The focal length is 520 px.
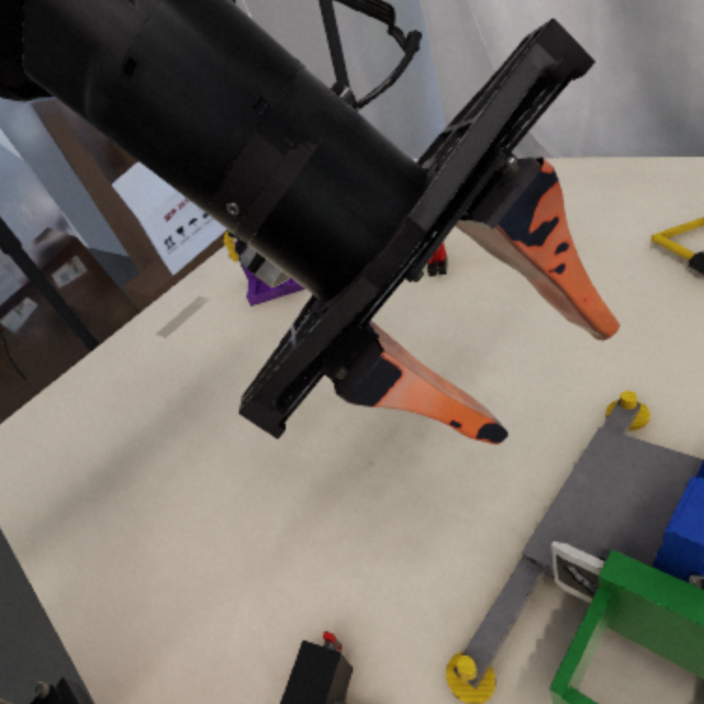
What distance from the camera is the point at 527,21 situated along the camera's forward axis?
0.642 metres

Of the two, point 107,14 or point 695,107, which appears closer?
point 107,14

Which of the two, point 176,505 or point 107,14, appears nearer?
point 107,14

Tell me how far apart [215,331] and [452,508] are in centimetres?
35.9

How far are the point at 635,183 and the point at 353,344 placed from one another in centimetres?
49.0

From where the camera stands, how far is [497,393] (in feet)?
1.345

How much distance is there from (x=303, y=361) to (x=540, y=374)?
27.8 centimetres

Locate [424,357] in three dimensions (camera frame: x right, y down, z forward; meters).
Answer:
(0.059, 0.007, 0.461)

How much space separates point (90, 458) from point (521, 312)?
43.0cm

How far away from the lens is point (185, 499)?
41.2cm

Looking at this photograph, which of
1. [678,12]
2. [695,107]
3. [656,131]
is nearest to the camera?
[678,12]

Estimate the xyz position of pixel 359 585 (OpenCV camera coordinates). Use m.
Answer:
(0.002, 0.148, 0.322)

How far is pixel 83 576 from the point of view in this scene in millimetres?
381

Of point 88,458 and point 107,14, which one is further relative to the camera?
point 88,458

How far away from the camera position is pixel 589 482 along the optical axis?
0.317m

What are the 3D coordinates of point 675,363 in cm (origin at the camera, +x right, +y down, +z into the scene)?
(21.7, 1.0, 38.8)

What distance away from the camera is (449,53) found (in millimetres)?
733

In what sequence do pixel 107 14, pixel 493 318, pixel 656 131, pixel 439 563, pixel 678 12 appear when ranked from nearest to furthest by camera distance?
pixel 107 14 → pixel 439 563 → pixel 493 318 → pixel 678 12 → pixel 656 131

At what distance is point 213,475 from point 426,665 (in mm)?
224

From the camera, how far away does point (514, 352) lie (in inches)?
17.22

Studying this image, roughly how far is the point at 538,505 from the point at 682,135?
509mm

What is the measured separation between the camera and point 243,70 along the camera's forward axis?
0.484 ft

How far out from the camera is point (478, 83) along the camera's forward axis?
742mm
